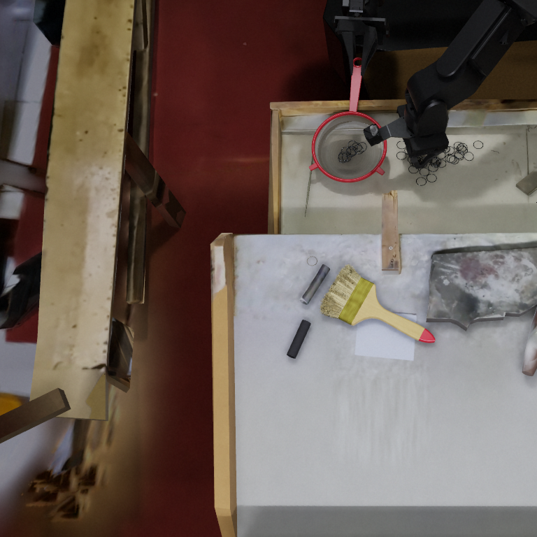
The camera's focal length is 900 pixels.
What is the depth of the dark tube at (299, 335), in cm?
139.5
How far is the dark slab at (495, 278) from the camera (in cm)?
149.1
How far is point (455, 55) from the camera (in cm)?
143.7
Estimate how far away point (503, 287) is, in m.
1.422
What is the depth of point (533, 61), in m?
1.928
